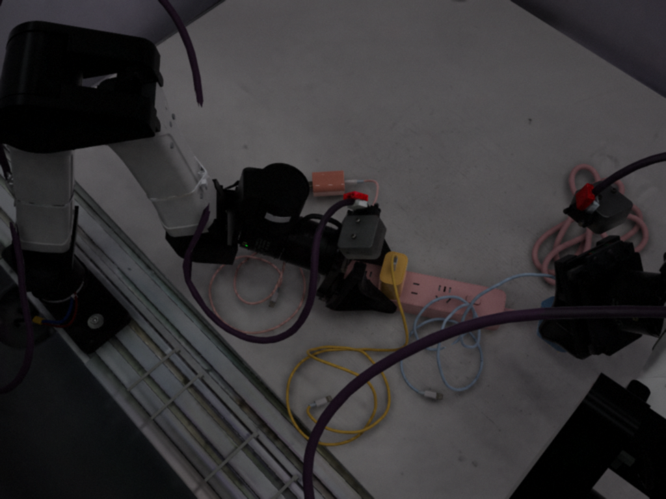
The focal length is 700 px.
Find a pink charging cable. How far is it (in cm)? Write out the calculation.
Location: (273, 297)
Opposite edges: (234, 275), (281, 284)
Span in pixels = √((281 - 234)² + (284 - 275)²) = 48 px
Physical span ≈ 6.2 cm
Depth = focal length × physical span / span in pixels = 700 × 6.2 / 48 = 90.4 cm
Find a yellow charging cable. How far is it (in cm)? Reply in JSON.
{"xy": [345, 347], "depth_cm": 84.3}
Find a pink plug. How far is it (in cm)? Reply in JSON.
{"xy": [324, 188], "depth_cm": 91.7}
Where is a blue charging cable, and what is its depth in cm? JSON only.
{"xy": [441, 297], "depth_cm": 81.4}
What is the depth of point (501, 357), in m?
0.834
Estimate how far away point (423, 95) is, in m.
1.035
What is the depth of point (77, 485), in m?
0.779
